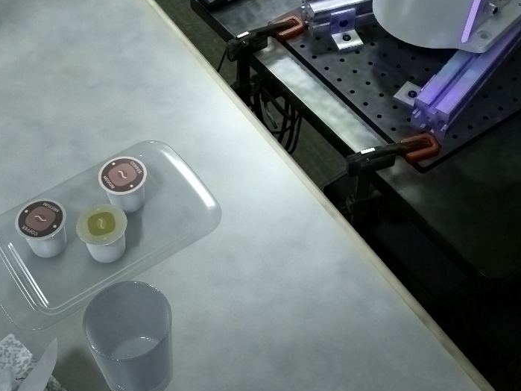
need width of the white coffee pod at (x=35, y=218)
=> approximately 48 mm
How far do you reckon the white coffee pod at (x=35, y=218) is from the drinking glass at (x=124, y=329)?
=> approximately 151 mm
Depth estimate for the white coffee pod at (x=35, y=218), please.
=> approximately 825 mm
